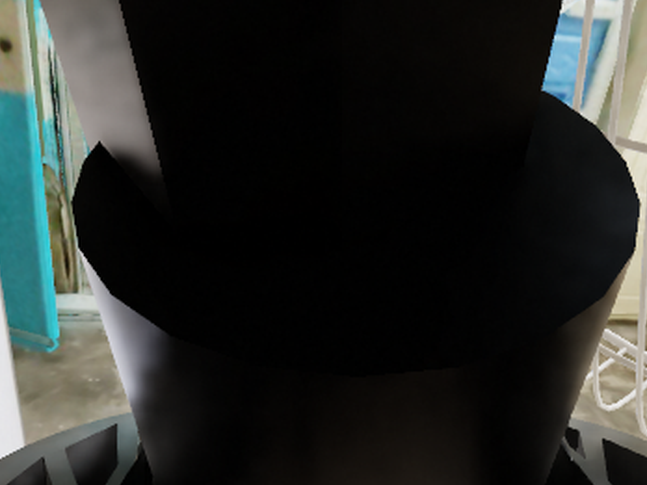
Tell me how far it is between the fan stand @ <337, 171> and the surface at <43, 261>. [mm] It's about 1216 millimeters.
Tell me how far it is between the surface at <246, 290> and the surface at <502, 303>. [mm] It's about 15 millimeters.
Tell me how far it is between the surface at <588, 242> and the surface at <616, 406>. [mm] It's about 134 millimeters.
